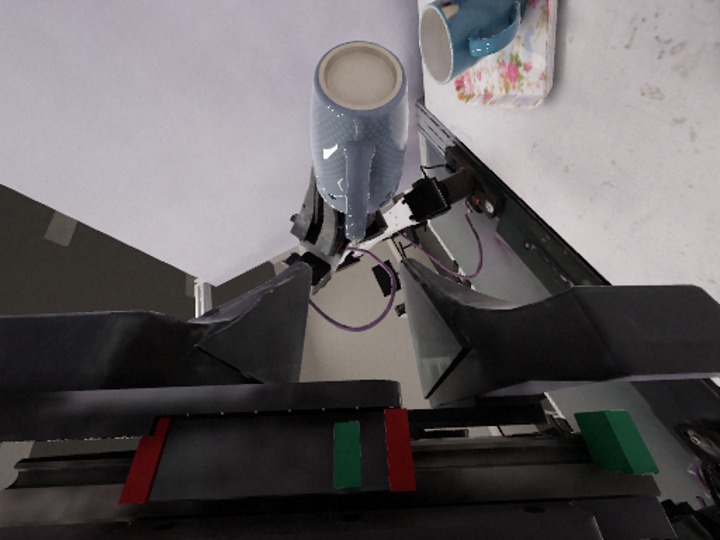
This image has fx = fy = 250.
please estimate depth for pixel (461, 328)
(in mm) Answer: 77 millimeters
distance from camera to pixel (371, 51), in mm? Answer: 129 millimeters
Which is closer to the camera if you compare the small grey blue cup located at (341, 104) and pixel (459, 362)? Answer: Pixel (459, 362)
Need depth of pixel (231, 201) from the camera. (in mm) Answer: 744 millimeters
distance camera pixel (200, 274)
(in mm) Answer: 942 millimeters
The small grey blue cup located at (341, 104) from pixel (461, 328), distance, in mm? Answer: 114 millimeters
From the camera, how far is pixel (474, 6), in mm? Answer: 274 millimeters
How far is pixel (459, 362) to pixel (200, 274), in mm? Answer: 1068 millimeters
